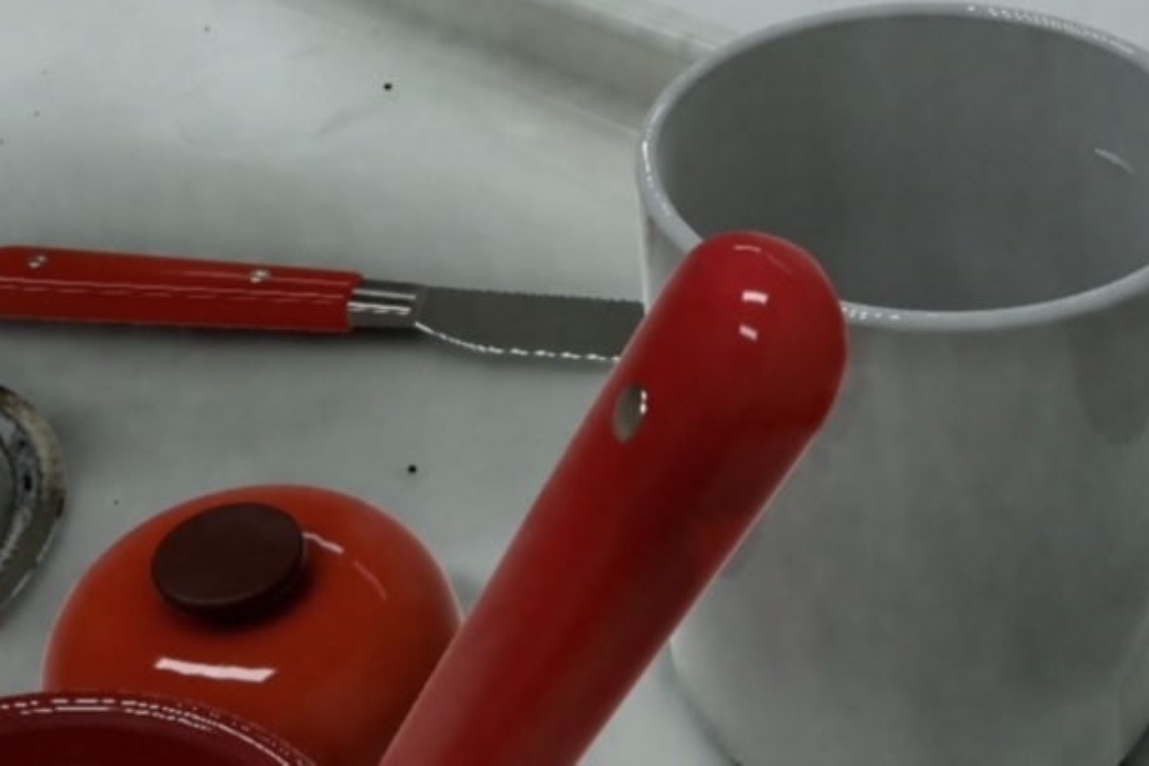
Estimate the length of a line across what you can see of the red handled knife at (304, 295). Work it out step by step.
Real size ≈ 1.4 cm
Opposite edges: (302, 329), (306, 267)
Apparent size = √((306 - 302)² + (329 - 267)²) = 62 px
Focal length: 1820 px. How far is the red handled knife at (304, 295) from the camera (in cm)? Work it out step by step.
Depth = focal length × real size / apparent size = 1820 × 1.4 / 62 = 41.1 cm
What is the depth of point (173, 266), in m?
0.385
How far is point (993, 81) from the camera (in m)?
0.281
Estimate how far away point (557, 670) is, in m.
0.139
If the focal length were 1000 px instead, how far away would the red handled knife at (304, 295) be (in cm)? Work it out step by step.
Depth = focal length × real size / apparent size = 1000 × 1.4 / 62 = 22.6 cm
